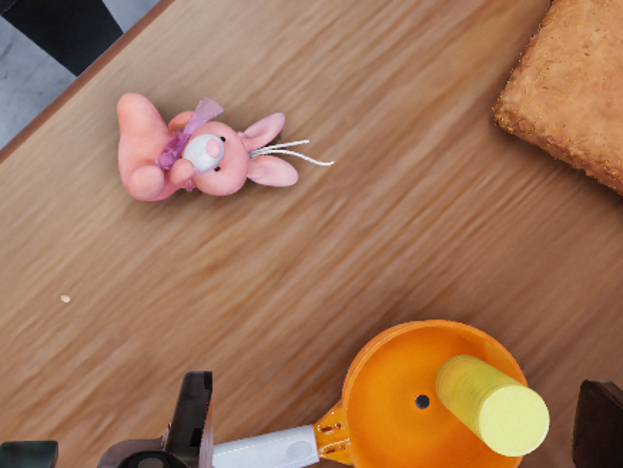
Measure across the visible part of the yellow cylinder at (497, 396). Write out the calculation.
Real size ~ 2.8 cm
Edges: (469, 428), (513, 379)
Apparent size = sqrt((513 - 469)**2 + (428 - 379)**2) = 66 px
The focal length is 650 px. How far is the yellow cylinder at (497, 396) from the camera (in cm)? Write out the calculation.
Depth = focal length * real size / apparent size = 650 * 2.8 / 66 = 27.6 cm
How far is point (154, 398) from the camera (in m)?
0.327
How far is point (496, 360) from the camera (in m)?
0.313
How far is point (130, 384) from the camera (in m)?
0.327
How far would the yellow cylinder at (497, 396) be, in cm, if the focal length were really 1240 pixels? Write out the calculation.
Depth = focal length * real size / apparent size = 1240 * 2.8 / 66 = 52.6 cm
